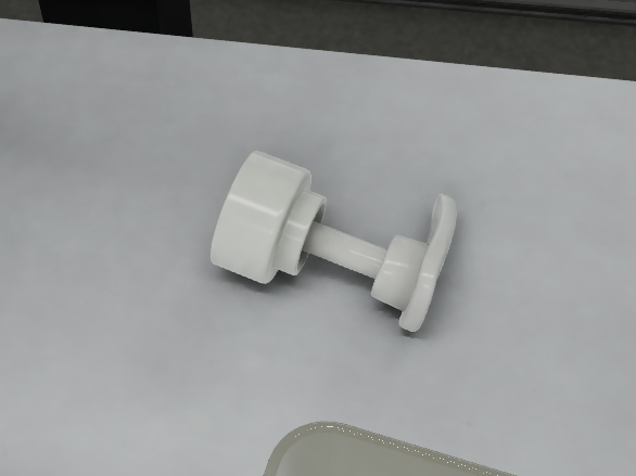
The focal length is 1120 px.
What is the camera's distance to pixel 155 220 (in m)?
0.354

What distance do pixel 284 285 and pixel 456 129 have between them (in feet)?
0.280

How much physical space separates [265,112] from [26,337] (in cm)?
11.5

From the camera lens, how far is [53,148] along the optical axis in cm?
37.2

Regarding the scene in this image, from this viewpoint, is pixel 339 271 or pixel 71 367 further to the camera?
pixel 339 271

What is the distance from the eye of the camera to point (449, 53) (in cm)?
124.6

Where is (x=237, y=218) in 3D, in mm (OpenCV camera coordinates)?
(-23, -6, 313)

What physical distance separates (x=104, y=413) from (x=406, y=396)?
86mm

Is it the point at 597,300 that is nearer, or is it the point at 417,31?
the point at 597,300

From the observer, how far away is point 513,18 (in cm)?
128.0

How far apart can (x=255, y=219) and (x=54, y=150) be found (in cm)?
9.6

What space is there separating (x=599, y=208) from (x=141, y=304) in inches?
5.77

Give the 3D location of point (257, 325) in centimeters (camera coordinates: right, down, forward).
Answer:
(-1.8, 2.6, 33.1)

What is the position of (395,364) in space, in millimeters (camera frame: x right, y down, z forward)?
(22, 37, 324)

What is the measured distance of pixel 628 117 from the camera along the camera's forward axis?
38.3 centimetres

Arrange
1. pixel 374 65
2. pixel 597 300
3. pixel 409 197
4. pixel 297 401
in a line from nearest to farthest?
pixel 297 401 → pixel 597 300 → pixel 409 197 → pixel 374 65

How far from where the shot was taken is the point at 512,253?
34.9 centimetres

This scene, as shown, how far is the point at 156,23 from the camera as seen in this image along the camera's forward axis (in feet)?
1.654

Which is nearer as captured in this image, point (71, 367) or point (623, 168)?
point (71, 367)

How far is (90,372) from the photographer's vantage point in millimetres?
320

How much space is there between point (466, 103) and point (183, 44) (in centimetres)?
10.3

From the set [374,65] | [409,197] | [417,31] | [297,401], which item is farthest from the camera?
[417,31]

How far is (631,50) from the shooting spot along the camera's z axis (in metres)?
1.251
